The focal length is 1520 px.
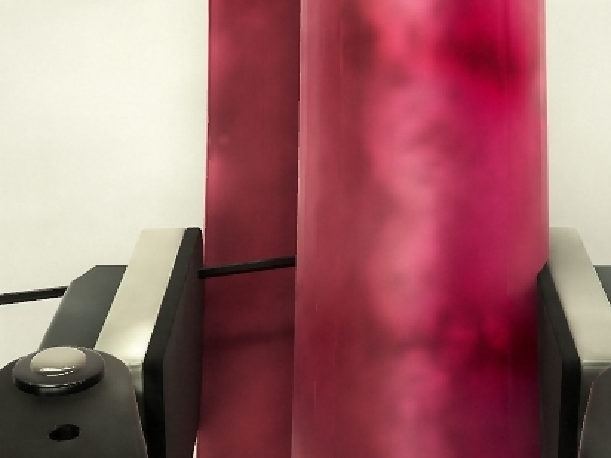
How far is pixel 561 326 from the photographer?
14.3cm

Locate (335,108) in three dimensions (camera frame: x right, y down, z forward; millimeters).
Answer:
(3, -12, 155)

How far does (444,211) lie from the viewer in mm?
150

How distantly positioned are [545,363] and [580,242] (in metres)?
0.020

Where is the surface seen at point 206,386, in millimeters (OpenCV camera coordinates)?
(-11, 18, 172)

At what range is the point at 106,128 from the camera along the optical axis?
0.227 metres

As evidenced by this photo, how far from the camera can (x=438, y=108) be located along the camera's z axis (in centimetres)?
15.2

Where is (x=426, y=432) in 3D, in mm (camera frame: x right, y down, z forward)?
(12, 19, 146)

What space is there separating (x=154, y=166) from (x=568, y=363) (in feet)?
0.336

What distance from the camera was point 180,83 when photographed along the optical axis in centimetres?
22.8

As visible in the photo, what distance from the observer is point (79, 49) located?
22.9cm

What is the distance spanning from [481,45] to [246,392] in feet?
0.157

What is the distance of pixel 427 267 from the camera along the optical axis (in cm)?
14.9

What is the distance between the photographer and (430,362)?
147 millimetres

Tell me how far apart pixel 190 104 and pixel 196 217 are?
1.7cm

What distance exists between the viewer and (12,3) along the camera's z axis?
0.758 ft
